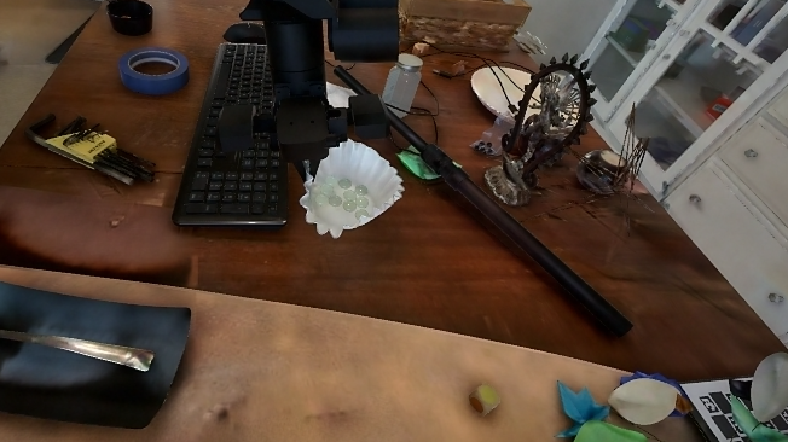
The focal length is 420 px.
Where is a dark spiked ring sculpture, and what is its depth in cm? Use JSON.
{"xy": [507, 188], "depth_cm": 64.4}
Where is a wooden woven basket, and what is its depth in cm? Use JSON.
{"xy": [484, 22], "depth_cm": 98.0}
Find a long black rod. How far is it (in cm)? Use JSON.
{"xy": [551, 263], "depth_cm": 53.1}
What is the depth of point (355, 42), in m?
0.38
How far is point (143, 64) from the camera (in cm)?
73.5
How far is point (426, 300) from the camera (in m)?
0.49
